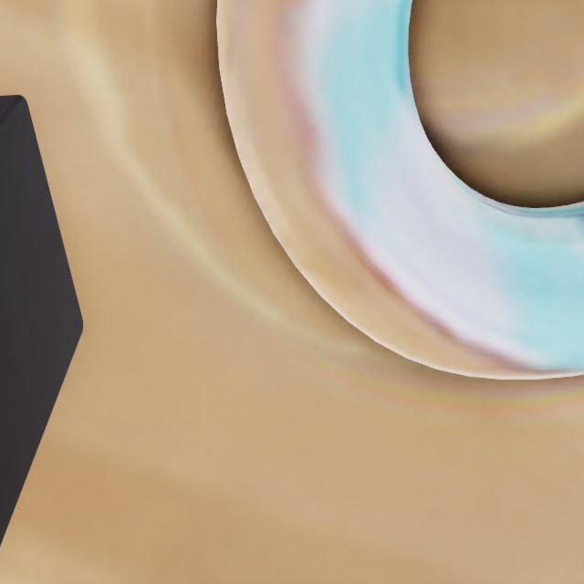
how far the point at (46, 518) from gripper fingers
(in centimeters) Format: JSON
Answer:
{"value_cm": 9.4}
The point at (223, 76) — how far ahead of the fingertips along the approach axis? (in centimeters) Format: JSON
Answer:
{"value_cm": 3.7}
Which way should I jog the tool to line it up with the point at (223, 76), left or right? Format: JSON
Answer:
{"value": "left"}
